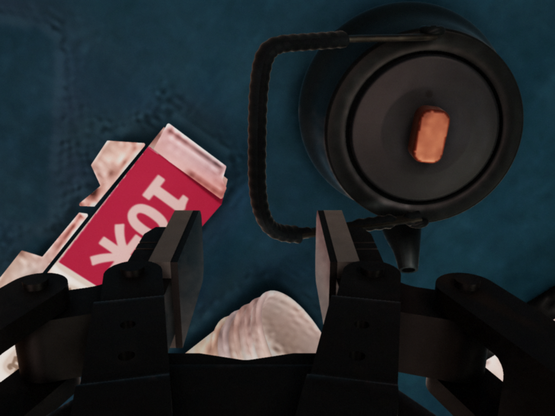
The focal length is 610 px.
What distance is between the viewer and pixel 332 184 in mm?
284

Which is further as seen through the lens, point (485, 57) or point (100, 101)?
point (100, 101)

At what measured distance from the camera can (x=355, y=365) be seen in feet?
0.284

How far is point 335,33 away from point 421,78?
0.042m

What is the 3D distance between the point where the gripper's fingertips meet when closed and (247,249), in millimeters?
159

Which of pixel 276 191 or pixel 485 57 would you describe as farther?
pixel 276 191

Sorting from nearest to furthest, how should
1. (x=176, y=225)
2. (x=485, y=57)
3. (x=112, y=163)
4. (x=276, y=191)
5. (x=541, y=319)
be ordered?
1. (x=541, y=319)
2. (x=176, y=225)
3. (x=485, y=57)
4. (x=112, y=163)
5. (x=276, y=191)

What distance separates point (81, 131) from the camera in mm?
302

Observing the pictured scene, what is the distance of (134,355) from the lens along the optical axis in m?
0.090

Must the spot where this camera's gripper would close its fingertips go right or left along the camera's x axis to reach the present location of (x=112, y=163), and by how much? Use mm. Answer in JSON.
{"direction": "left", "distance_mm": 71}

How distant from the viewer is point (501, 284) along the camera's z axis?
0.332 m

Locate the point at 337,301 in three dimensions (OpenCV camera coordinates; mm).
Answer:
(10, 16, 104)

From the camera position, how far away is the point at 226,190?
313mm

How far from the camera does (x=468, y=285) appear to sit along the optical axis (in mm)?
118

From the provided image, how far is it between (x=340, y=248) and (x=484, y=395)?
44 mm

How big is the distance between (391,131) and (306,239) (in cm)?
10.1

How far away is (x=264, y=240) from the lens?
12.69 inches

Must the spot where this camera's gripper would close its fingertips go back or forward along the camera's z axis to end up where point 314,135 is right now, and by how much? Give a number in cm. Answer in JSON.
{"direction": "forward", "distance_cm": 9.6}

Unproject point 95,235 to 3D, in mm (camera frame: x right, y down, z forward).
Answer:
(-83, 12, 277)

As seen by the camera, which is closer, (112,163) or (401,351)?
(401,351)

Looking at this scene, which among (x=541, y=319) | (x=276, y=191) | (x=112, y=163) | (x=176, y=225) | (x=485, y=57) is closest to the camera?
(x=541, y=319)

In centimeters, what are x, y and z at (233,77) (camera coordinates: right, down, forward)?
(-2.2, -6.3, 29.4)

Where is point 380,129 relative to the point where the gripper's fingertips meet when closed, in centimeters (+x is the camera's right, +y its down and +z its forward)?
(4.6, -4.3, 7.1)

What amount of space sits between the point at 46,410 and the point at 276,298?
0.203m

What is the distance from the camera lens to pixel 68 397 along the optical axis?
0.125 m

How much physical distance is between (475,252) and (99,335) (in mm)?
268

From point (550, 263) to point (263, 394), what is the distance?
11.08 inches
